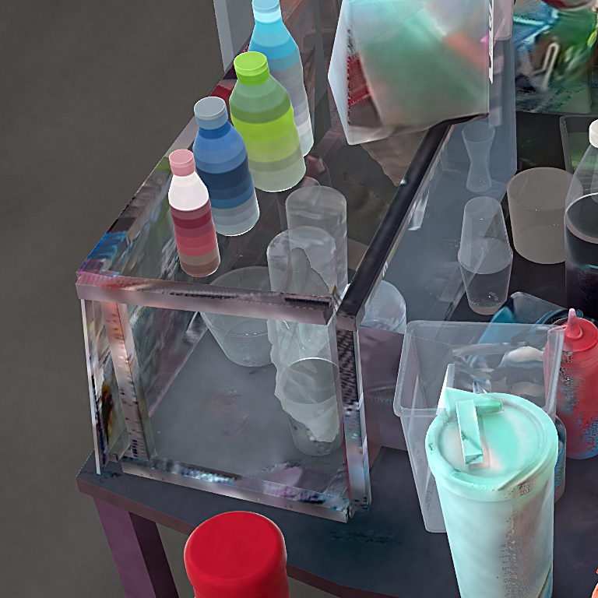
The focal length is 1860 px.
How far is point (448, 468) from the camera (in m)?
1.739
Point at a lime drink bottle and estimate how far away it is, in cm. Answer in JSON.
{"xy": [276, 131], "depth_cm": 189.7}
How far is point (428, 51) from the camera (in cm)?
194.9
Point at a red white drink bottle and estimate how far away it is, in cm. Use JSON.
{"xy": [190, 195], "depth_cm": 178.4}
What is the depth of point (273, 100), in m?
1.883
